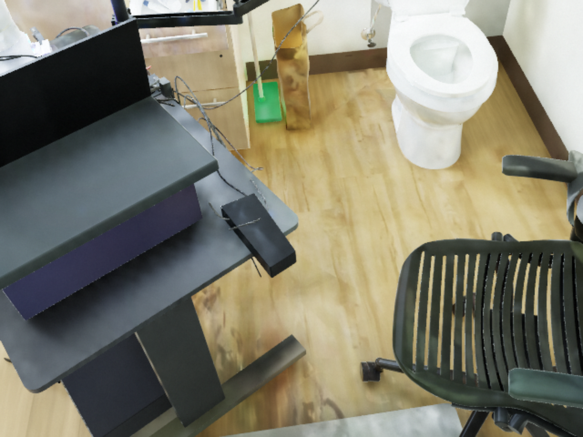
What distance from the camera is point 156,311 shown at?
3.742ft

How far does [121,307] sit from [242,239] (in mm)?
265

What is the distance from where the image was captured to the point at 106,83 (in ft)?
4.00

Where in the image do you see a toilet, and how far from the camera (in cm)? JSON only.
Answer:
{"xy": [405, 35], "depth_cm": 216.7}

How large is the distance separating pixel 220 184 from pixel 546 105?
1.55 m

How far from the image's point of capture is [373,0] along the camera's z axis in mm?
2504

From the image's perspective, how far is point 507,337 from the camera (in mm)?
1357

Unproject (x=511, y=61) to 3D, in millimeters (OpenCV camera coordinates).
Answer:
(942, -673, 2611)

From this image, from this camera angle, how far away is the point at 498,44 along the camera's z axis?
8.912 ft

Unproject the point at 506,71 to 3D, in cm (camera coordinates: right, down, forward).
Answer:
(94.0, -64.5, 267.3)

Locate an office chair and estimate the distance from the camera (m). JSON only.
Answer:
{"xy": [502, 353], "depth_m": 1.328}

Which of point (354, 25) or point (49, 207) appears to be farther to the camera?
point (354, 25)

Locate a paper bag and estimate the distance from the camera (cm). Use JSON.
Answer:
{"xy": [291, 72], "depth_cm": 228.6}

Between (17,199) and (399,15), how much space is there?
1.57 meters

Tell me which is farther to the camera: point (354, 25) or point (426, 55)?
point (354, 25)

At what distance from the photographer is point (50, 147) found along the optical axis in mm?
1233

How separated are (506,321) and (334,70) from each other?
1654 mm

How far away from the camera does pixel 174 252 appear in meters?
1.23

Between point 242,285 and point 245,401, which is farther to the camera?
point 242,285

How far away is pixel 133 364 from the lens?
1.70m
